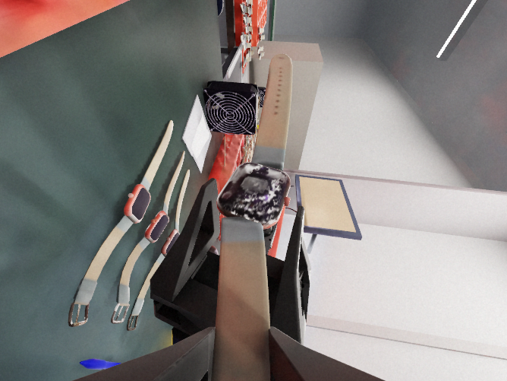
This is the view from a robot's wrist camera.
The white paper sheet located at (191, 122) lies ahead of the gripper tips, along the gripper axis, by 323 mm.
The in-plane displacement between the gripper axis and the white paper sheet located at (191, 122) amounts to 116 mm to the left and 202 mm up.
